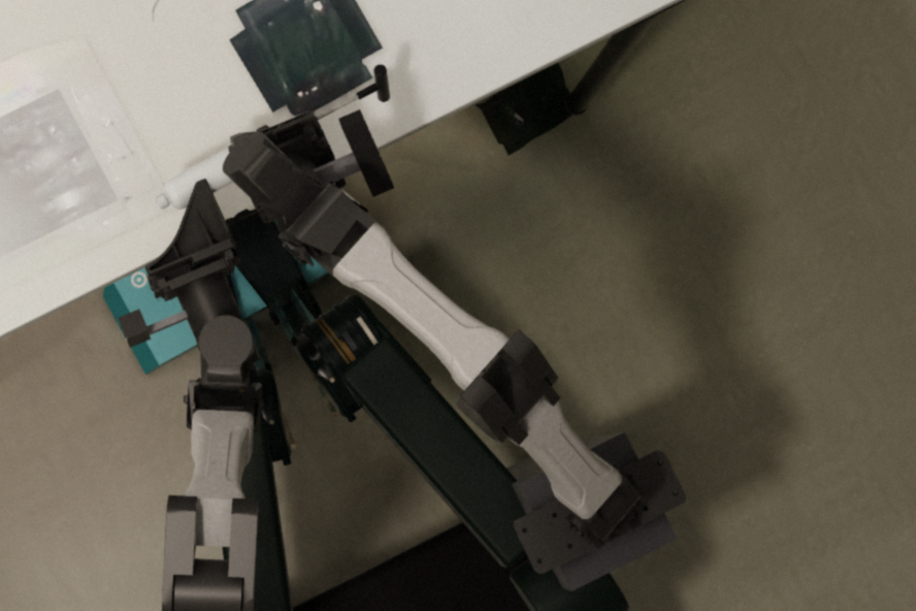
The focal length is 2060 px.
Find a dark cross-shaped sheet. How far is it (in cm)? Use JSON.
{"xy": [298, 28], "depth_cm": 241.3}
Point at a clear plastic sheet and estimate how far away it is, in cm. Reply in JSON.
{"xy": [54, 155], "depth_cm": 238.5}
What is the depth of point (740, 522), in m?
3.13
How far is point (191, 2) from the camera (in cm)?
241.3
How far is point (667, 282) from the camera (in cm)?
316.1
